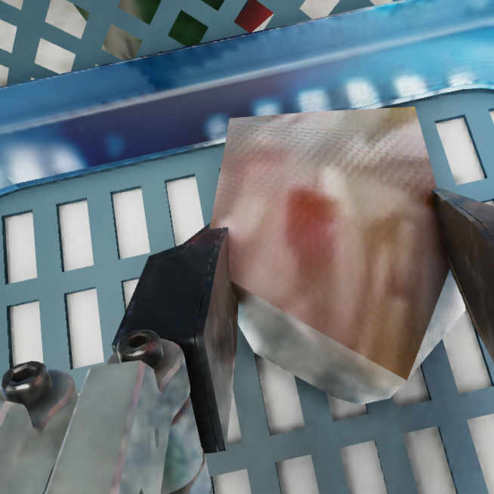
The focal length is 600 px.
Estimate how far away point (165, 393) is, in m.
0.070
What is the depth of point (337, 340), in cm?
10.9
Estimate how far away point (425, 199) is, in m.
0.131
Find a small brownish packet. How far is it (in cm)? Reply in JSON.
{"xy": [308, 294], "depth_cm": 11.2}
